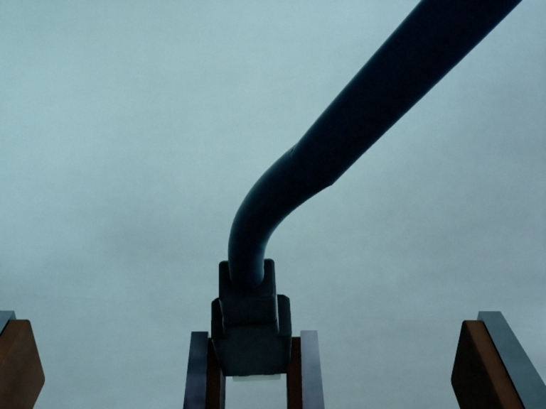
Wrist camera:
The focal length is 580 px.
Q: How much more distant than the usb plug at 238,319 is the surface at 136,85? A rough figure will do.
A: approx. 14 centimeters
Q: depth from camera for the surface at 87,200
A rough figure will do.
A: approx. 29 centimeters
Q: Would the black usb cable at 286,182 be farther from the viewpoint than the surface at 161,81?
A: nope
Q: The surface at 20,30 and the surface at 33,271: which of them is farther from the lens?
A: the surface at 33,271
